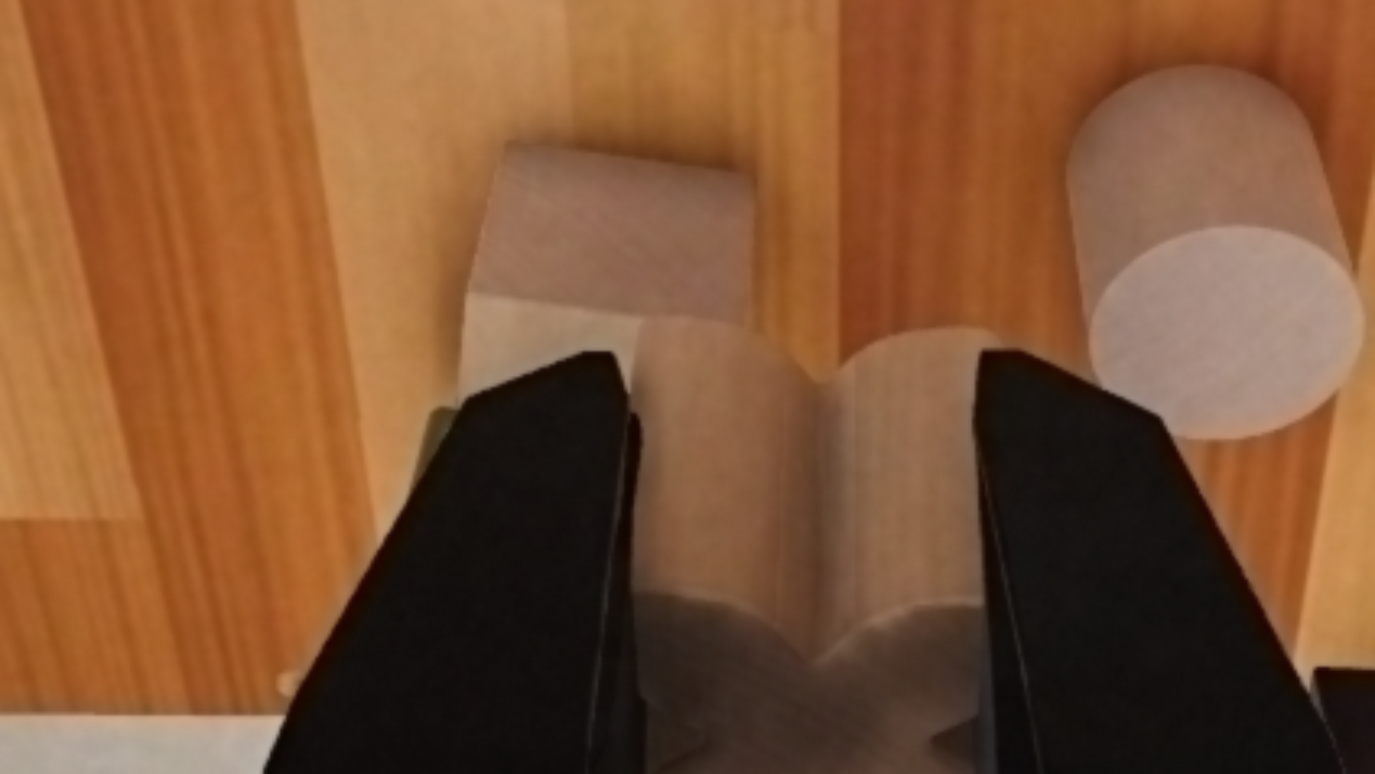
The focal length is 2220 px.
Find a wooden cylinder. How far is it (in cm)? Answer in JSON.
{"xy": [1236, 190], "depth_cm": 22.3}
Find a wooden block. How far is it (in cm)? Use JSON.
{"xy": [765, 681], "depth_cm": 12.8}
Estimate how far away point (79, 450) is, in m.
0.276
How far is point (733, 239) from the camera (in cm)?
24.0
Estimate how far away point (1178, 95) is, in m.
0.238
